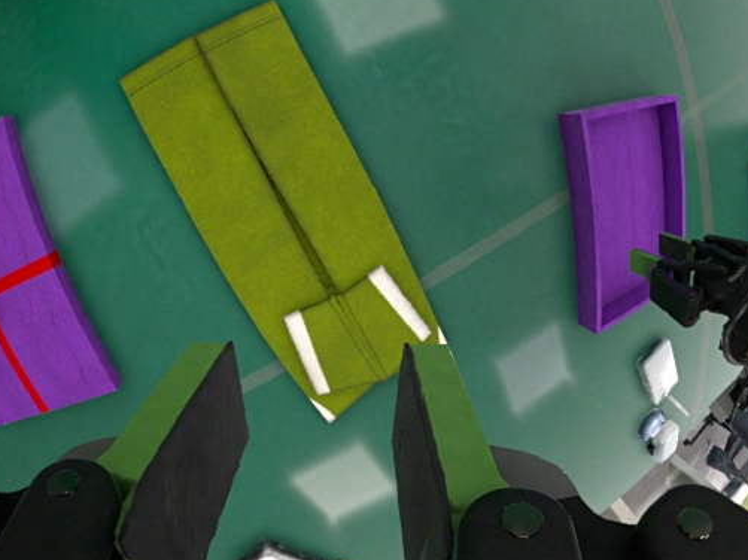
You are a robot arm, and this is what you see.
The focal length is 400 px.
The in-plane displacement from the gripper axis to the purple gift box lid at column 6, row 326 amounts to 35.1 centimeters to the left and 9.1 centimeters down.
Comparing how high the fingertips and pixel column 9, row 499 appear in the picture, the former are higher.
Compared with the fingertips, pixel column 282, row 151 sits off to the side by 6.0 centimeters to the left.
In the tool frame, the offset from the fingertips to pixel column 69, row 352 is 28.0 centimeters to the left, 12.1 centimeters down and 21.6 centimeters forward.
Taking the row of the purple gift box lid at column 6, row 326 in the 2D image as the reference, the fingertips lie below it.
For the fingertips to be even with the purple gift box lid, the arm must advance 19.7 centimeters.
